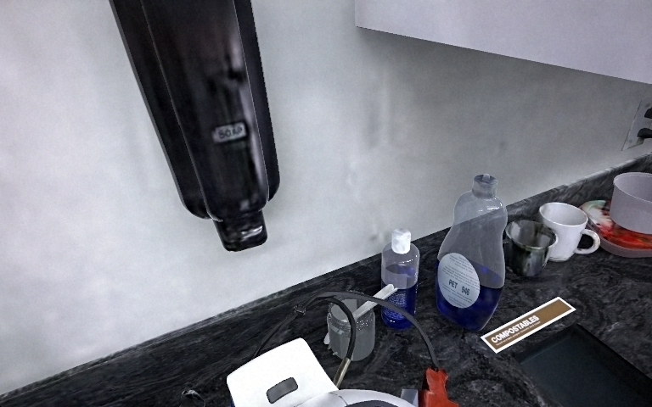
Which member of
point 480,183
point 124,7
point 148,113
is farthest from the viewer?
point 480,183

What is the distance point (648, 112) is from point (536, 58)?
2.458 ft

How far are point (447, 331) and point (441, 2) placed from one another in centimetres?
49.8

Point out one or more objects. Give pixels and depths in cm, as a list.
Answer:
- metallic cup (528,242): 72.8 cm
- white mug (548,214): 74.5 cm
- large dish soap bottle (461,301): 58.1 cm

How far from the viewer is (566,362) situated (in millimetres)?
781

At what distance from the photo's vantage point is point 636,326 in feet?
1.921

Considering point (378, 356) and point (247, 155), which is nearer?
point (247, 155)

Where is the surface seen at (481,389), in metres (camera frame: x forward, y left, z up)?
(0.519, -0.221, -0.264)

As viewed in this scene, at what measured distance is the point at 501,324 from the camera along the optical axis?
1.994 ft

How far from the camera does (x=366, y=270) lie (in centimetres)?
61.3

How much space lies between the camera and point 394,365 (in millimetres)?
559

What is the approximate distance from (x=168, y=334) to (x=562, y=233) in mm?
691

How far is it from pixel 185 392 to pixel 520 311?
1.762ft

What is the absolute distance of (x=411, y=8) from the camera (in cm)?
32.5

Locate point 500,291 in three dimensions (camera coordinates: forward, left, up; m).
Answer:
(0.537, -0.256, -0.129)

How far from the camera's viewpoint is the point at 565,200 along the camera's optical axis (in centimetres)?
77.8

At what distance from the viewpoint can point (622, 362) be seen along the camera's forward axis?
0.546 m

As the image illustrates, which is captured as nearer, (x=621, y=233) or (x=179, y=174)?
(x=179, y=174)
